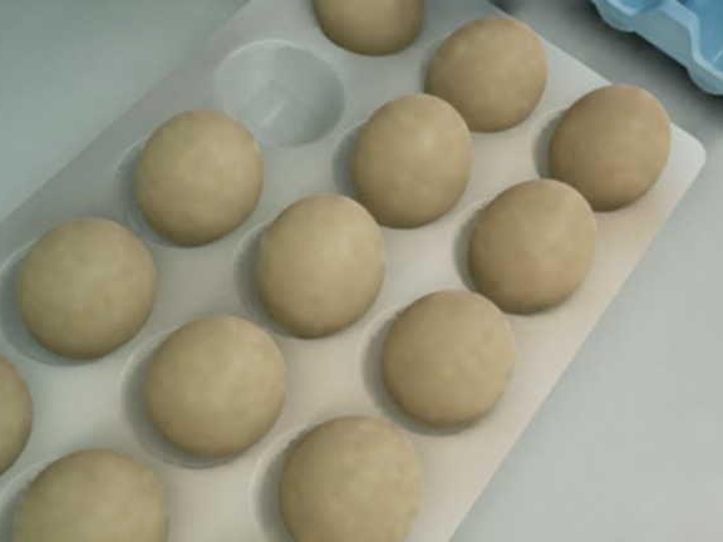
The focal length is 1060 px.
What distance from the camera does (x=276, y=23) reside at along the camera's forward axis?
0.390 metres

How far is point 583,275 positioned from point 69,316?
0.163 meters

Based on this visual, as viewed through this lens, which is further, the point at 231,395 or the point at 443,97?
the point at 443,97

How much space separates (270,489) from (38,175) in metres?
0.145

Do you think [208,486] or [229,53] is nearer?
[208,486]

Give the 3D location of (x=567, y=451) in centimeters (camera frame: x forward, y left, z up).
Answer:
(36.1, -7.1, -6.2)

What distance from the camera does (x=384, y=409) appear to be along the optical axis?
1.131 ft

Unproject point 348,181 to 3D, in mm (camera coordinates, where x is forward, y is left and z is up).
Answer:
(382, 5, 32)

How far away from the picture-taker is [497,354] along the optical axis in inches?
12.41

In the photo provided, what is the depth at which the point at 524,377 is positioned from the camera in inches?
13.38

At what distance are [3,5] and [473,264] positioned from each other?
0.685 feet

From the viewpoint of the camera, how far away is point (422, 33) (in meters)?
0.400

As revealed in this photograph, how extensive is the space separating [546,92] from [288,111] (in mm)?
97

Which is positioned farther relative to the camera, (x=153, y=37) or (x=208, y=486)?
(x=153, y=37)

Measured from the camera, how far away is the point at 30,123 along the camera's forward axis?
387 mm

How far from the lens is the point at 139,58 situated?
0.408 metres

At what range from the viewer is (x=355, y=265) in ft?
1.062
